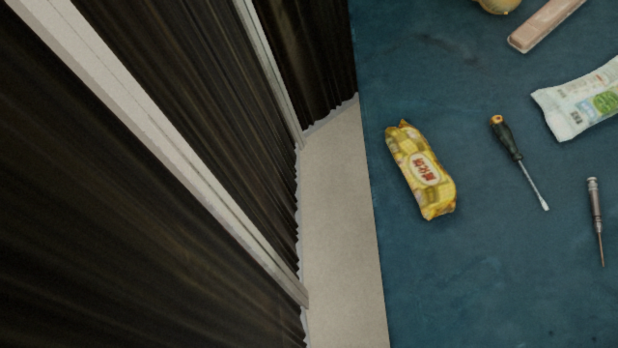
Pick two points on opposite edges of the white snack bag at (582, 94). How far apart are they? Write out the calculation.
True size ≈ 9.3 cm
Opposite edges: (576, 79), (594, 123)
Size in pixels = sqrt((594 - 576)^2 + (123 - 79)^2) = 48 px
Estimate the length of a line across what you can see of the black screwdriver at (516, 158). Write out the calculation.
True size ≈ 19.8 cm
Opposite edges: (494, 116), (545, 210)
Size in pixels = sqrt((545 - 494)^2 + (210 - 116)^2) = 107 px
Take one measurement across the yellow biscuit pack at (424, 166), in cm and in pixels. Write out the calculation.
True size ≈ 6.7 cm
Opposite edges: (404, 176), (437, 160)
Size in pixels = sqrt((437 - 404)^2 + (176 - 160)^2) = 37 px
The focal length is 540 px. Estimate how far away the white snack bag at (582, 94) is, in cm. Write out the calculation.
Distance = focal length * true size / size in pixels = 540 * 9.3 / 48 = 104.6 cm
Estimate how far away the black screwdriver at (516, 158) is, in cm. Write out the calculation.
Distance = focal length * true size / size in pixels = 540 * 19.8 / 107 = 99.9 cm
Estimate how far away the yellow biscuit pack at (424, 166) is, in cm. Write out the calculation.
Distance = focal length * true size / size in pixels = 540 * 6.7 / 37 = 97.8 cm
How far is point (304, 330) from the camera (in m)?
1.61
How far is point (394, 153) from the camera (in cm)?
103.0
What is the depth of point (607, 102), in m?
0.98
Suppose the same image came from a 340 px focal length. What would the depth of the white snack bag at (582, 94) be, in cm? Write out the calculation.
Distance = focal length * true size / size in pixels = 340 * 9.3 / 48 = 65.9 cm
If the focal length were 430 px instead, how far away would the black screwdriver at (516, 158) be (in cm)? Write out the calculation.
Distance = focal length * true size / size in pixels = 430 * 19.8 / 107 = 79.6 cm
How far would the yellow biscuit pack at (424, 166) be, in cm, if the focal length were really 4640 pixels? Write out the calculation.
Distance = focal length * true size / size in pixels = 4640 * 6.7 / 37 = 840.2 cm
